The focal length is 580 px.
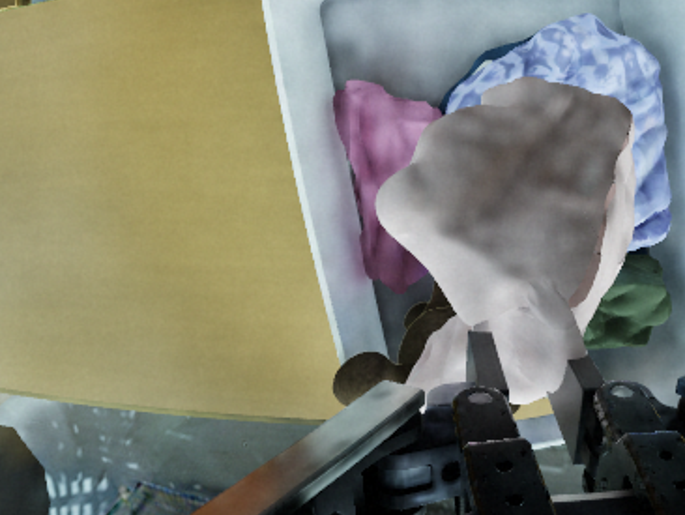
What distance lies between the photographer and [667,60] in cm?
38.1

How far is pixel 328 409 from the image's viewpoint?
1.959ft

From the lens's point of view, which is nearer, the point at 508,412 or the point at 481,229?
the point at 508,412

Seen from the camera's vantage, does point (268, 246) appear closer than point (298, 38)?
No

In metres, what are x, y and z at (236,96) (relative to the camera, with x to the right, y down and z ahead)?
(-0.101, -0.149, 0.526)

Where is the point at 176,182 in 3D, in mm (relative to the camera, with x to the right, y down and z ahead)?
(-164, -73, 557)

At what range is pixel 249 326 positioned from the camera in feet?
1.919

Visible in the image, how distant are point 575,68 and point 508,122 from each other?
268 mm

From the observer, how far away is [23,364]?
647mm

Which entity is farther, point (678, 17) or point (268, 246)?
point (268, 246)

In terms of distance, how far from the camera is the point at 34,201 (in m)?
0.587

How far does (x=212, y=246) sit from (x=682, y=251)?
0.433m

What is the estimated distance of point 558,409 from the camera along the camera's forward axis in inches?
5.72

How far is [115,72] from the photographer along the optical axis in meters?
0.537

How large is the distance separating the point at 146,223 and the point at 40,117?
173mm

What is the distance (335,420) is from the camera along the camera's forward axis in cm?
10.7

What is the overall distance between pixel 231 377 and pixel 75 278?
0.205m
